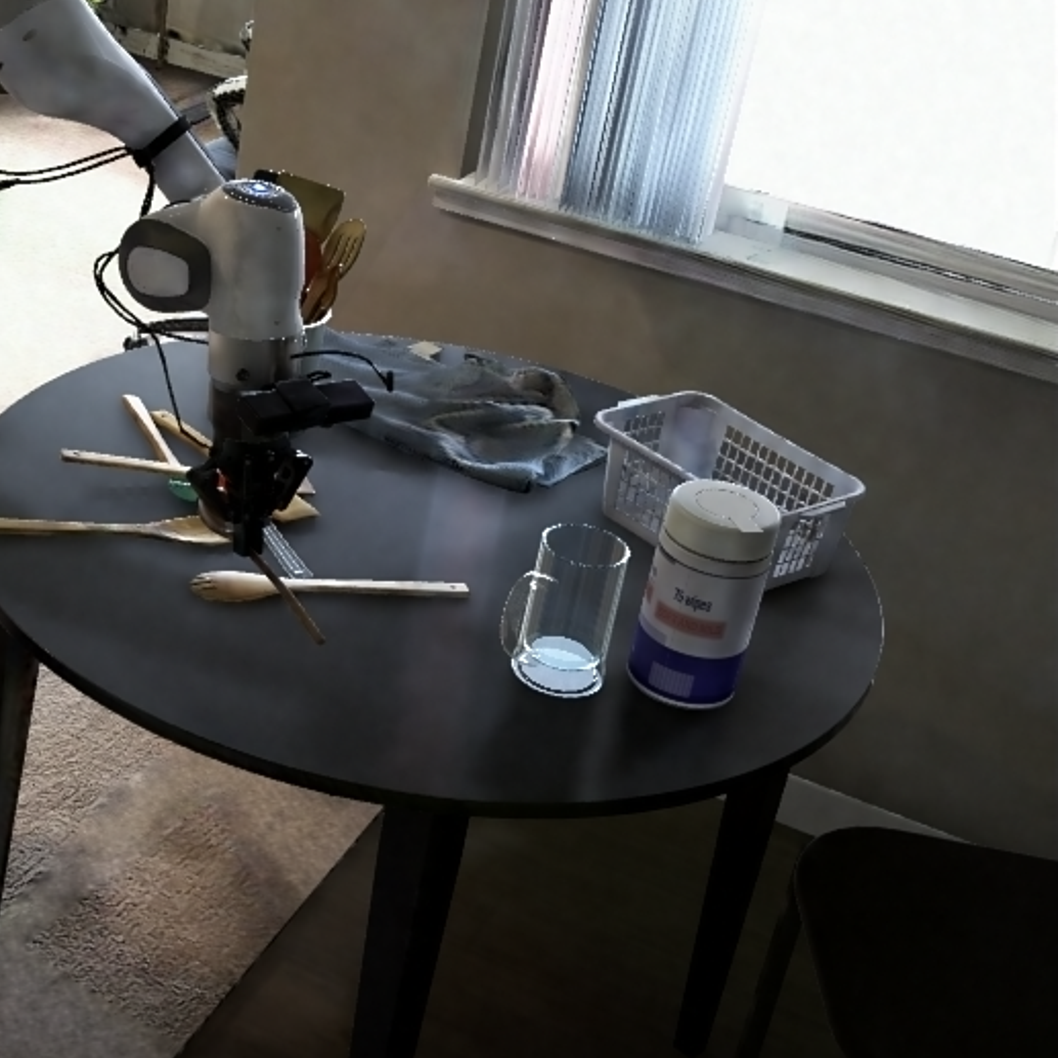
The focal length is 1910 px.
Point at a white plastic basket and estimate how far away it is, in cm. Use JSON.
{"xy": [698, 412], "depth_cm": 232.1}
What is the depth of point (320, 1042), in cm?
250.1
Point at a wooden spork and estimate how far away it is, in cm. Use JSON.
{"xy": [459, 588], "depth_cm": 205.8}
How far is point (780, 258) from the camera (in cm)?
276.4
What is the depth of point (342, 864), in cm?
282.9
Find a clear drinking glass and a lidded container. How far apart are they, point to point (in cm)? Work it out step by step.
Clear drinking glass: at (574, 619), depth ≈ 186.5 cm
Lidded container: at (707, 592), depth ≈ 184.9 cm
Offset across the image ≈ 12.9 cm
Depth offset = 186.5 − 184.9 = 1.6 cm
Total distance = √(offset across the image² + depth offset²) = √(12.9² + 1.6²) = 13.0 cm
